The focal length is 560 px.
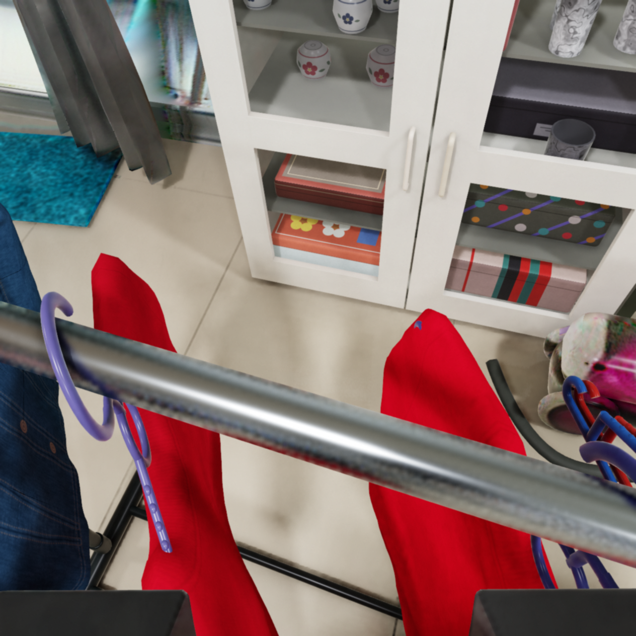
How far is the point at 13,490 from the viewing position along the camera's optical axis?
0.461 metres

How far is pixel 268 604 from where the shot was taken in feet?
3.327

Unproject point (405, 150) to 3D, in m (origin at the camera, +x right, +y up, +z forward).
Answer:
(0.150, 0.286, 0.948)

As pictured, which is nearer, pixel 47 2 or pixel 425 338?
pixel 425 338

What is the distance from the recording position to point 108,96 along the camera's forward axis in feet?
4.581

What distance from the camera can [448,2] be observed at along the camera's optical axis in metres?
0.734

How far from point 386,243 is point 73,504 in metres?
0.796

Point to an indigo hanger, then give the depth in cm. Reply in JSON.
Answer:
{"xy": [592, 452], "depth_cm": 18.7}

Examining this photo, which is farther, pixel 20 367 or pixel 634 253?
pixel 634 253

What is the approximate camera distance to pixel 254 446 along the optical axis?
1183 millimetres

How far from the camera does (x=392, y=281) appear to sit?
125.2 cm

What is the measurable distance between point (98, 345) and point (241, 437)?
6.3 cm

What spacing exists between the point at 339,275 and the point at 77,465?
70.3 cm

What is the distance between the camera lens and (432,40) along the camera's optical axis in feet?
2.564

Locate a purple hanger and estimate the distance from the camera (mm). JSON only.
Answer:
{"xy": [96, 429], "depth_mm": 210}

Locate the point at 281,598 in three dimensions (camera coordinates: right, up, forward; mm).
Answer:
(-66, -515, 1018)

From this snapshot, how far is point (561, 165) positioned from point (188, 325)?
891mm

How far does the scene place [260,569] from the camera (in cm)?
104.7

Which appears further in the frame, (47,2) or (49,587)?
(47,2)
